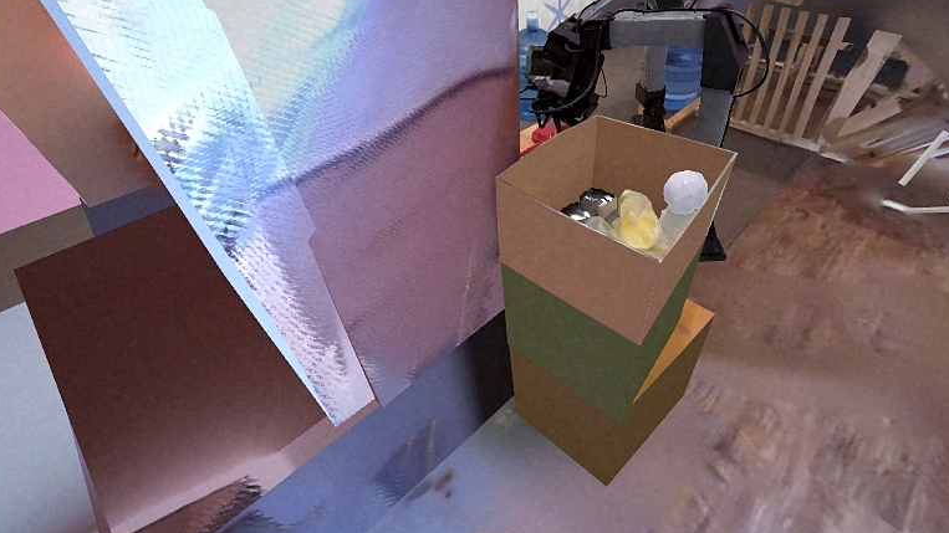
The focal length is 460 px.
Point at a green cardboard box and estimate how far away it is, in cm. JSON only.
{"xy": [591, 337], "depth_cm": 74.4}
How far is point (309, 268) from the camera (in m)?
0.562
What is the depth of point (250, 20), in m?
0.399
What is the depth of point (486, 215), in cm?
74.4
